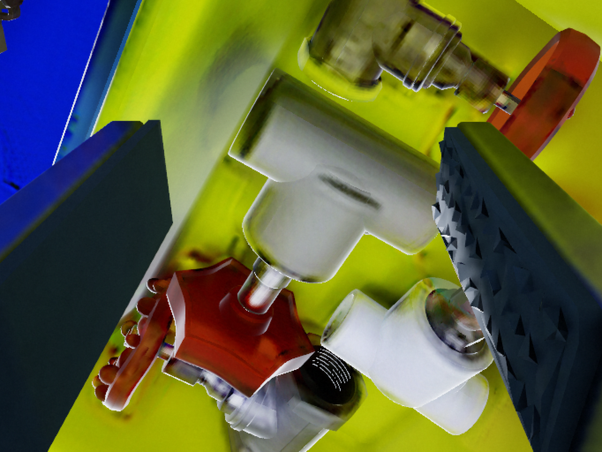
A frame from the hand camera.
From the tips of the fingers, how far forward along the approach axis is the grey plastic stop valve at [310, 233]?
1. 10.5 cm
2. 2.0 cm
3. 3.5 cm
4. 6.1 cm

4. 6.1 cm

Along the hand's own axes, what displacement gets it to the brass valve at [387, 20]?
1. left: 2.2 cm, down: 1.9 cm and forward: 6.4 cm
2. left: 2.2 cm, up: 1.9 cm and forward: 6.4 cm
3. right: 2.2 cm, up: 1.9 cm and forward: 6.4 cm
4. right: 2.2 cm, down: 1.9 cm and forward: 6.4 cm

3. right: 2.2 cm, up: 1.9 cm and forward: 6.4 cm

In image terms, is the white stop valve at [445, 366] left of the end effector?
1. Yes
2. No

2. No

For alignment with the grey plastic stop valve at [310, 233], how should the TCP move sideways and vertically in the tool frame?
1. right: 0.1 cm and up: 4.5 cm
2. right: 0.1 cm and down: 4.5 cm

2. right: 0.1 cm and down: 4.5 cm

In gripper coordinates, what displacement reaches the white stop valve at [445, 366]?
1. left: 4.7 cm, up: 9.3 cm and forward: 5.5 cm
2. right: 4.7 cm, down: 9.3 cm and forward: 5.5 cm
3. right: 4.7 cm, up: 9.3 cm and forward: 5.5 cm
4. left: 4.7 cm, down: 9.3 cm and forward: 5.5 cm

2. right: 4.7 cm, down: 9.3 cm and forward: 5.5 cm

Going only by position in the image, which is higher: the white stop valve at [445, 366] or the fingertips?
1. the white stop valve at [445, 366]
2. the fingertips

2. the fingertips

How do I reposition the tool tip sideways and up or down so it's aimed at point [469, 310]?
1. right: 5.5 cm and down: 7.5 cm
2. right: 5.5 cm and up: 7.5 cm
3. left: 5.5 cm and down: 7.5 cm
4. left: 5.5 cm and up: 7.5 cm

1. right: 5.5 cm and down: 7.5 cm

